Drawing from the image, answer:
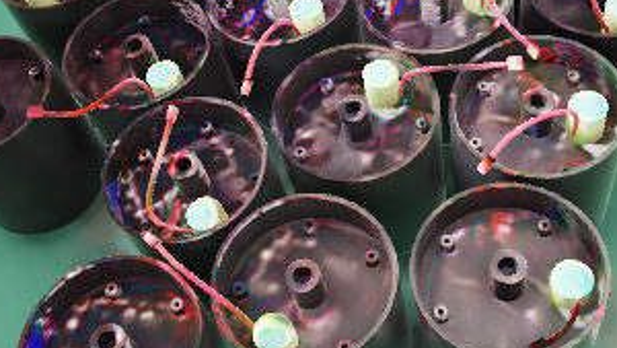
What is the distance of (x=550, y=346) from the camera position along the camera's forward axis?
1.020 feet

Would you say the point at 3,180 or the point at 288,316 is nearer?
the point at 288,316

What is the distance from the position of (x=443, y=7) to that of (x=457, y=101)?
5.3 centimetres

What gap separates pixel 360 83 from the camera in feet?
1.286

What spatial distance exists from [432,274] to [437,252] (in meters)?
0.010

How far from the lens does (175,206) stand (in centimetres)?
37.3

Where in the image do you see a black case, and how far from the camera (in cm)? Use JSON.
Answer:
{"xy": [11, 157], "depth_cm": 39.7}

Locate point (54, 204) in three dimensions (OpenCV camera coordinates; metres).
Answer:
(-0.132, 0.016, 0.435)

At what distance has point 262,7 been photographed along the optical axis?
429 mm

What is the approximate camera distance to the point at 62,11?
43.5cm

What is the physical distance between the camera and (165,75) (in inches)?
15.49

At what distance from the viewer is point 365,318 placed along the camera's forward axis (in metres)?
0.330

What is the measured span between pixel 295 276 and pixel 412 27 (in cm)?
14.6

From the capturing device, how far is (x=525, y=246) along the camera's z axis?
33.4 cm

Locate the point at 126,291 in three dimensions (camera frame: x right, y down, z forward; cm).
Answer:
(-7.7, 5.0, 35.5)

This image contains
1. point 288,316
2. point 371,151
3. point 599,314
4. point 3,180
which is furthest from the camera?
point 3,180

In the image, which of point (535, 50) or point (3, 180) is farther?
point (3, 180)

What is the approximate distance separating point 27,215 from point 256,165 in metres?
0.136
